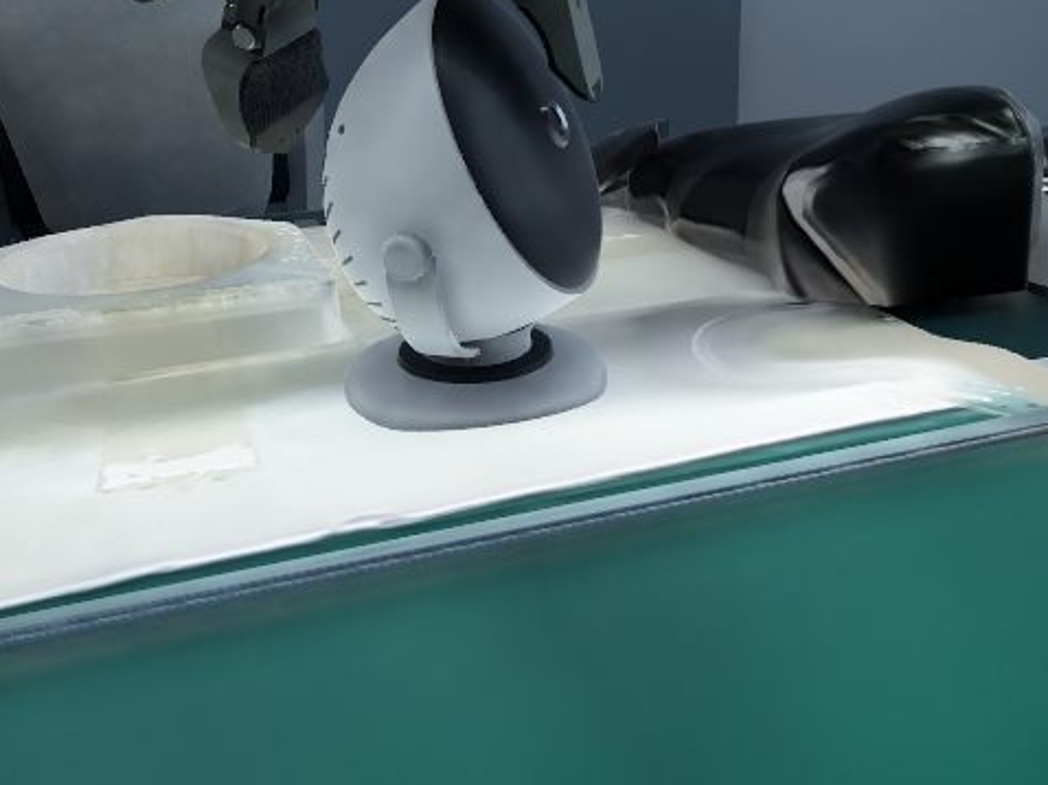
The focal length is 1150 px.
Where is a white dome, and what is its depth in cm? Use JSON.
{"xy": [503, 156], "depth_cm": 35.1}
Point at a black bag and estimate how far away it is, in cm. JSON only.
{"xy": [873, 189], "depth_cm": 46.8}
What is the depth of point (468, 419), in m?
0.379
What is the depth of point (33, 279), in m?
0.515
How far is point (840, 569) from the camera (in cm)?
30.6
